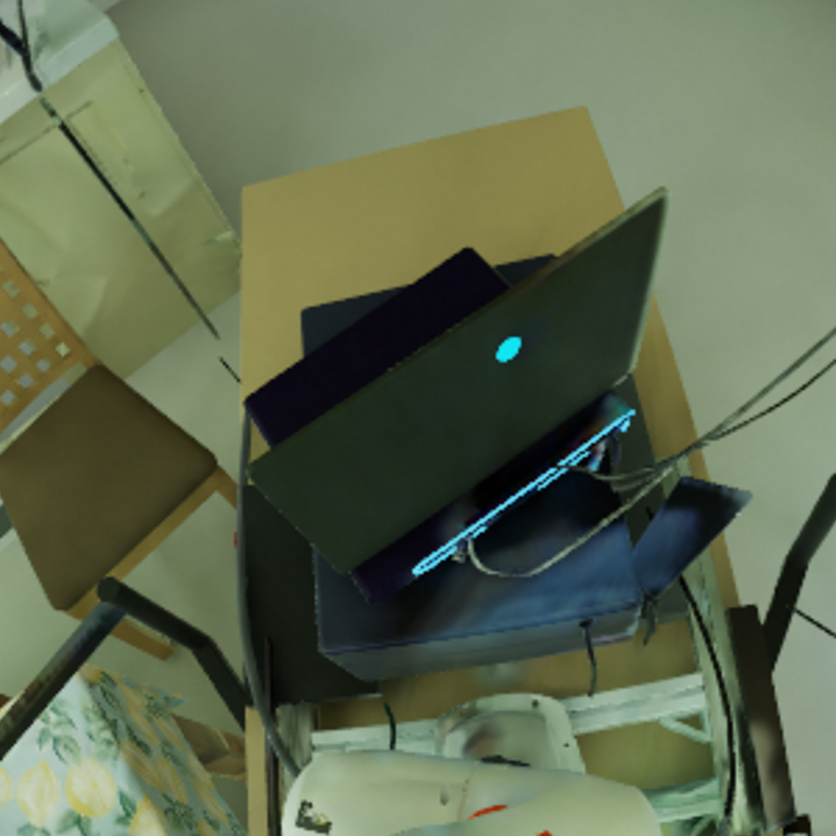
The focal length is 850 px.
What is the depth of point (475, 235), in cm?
124.6
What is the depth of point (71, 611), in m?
1.527
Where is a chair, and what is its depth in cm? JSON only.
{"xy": [71, 500], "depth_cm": 157.3}
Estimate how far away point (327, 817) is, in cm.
49.2
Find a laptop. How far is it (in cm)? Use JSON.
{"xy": [405, 444], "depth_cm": 66.8}
